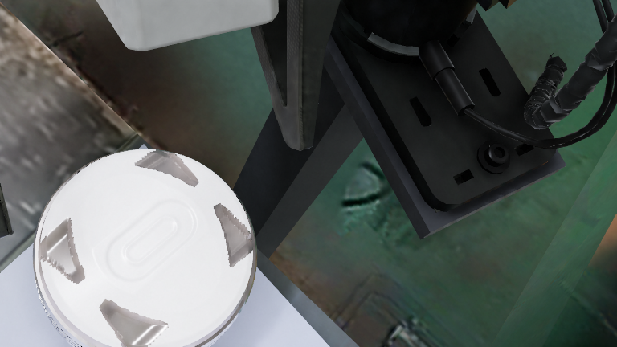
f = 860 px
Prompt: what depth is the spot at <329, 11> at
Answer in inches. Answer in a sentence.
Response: It's roughly 10.2 inches from the lens.

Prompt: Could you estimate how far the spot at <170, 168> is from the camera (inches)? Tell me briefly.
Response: About 12.9 inches.

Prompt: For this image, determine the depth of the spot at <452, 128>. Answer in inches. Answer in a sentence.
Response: It's roughly 15.2 inches from the lens.

